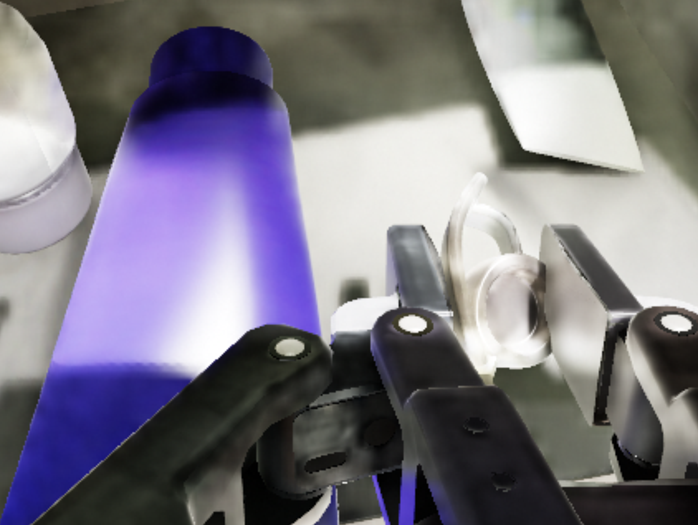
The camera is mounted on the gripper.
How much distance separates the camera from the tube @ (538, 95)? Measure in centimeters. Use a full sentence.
The estimated depth of the tube @ (538, 95) from the camera is 22.9 cm.

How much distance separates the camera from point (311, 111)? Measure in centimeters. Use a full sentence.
The estimated depth of point (311, 111) from the camera is 25.7 cm.

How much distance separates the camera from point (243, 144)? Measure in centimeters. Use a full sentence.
The estimated depth of point (243, 144) from the camera is 20.1 cm.

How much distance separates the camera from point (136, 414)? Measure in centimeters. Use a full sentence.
The estimated depth of point (136, 414) from the camera is 16.4 cm.

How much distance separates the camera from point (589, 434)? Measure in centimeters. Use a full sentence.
The estimated depth of point (589, 434) from the camera is 19.6 cm.

